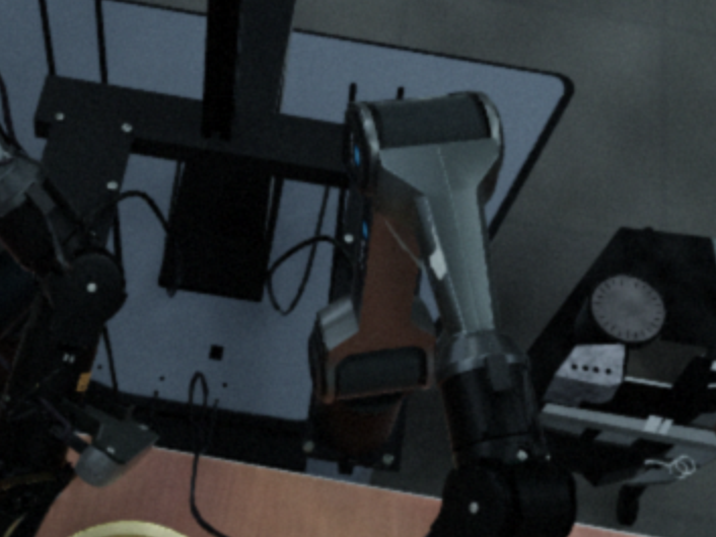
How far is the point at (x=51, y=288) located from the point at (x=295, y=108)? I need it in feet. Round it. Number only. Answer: 3
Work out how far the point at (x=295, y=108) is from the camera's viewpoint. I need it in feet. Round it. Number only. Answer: 7
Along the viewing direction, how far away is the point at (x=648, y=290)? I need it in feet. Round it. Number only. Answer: 6
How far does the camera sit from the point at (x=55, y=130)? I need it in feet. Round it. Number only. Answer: 5
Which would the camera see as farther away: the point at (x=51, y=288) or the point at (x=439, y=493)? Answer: point at (x=439, y=493)
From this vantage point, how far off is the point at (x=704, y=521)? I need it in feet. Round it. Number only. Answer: 7
